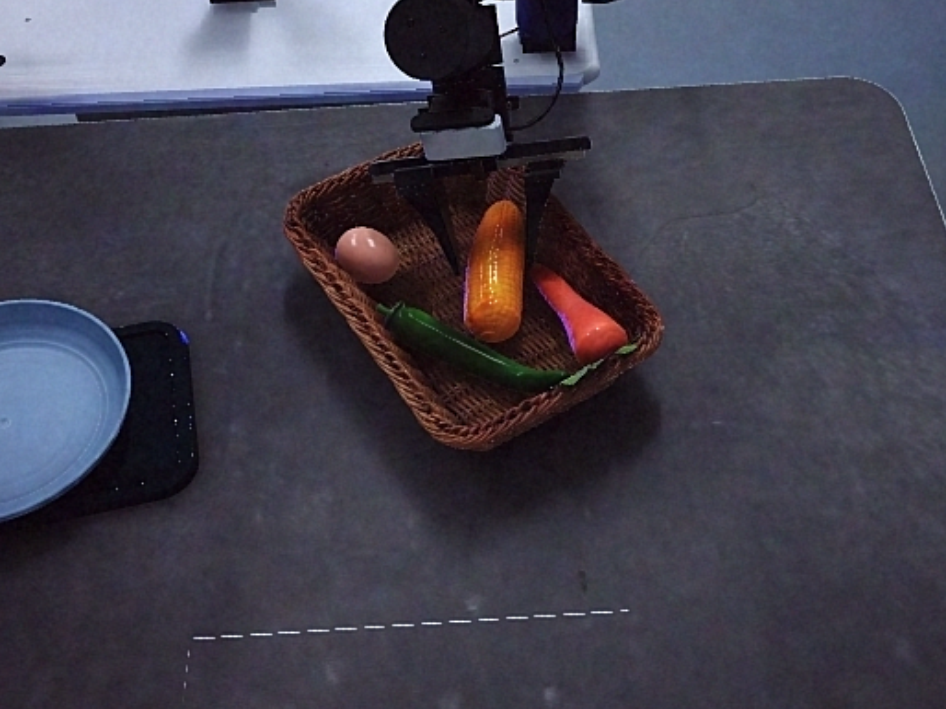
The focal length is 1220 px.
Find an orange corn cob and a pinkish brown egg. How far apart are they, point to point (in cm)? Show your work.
Orange corn cob: pixel (486, 266), depth ≈ 94.7 cm
Pinkish brown egg: pixel (380, 258), depth ≈ 96.5 cm
Gap across the image ≈ 8.5 cm
Depth gap = 96.5 - 94.7 = 1.8 cm
Total distance = sqrt(gap across the image^2 + depth gap^2) = sqrt(8.5^2 + 1.8^2) = 8.7 cm
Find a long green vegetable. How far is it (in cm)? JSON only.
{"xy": [466, 360], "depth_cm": 92.1}
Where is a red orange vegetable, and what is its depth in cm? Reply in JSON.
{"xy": [584, 326], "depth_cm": 90.0}
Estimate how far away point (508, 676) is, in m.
0.80
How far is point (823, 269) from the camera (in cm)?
102.7
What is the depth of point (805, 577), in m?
0.85
